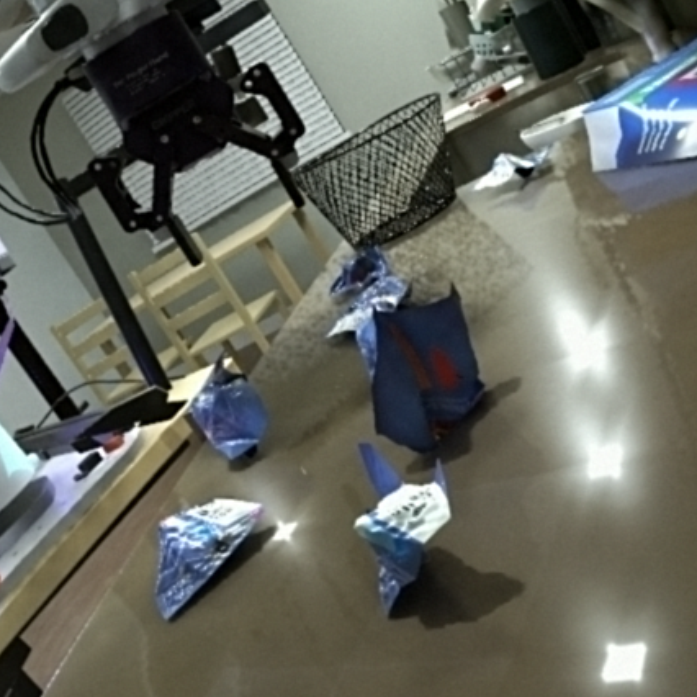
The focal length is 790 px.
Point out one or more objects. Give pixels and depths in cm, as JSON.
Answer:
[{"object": "black mesh basket", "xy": [437, 208], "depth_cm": 83.6}, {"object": "blue wrapper", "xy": [231, 401], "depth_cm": 46.3}]

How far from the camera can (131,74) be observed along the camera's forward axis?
18.62 inches

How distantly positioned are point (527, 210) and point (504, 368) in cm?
29.8

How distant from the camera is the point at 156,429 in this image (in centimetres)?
86.8

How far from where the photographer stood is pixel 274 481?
0.42m

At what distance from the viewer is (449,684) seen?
211mm

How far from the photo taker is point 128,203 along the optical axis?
1.813 ft

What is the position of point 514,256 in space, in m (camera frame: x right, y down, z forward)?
(0.116, -0.066, 0.550)

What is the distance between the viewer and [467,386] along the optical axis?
14.47 inches

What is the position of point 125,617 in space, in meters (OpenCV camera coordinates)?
(-0.111, 0.131, 0.365)

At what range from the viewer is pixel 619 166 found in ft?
2.02

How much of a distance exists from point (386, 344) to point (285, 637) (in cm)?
12.8

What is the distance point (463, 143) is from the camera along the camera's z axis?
1.58 meters
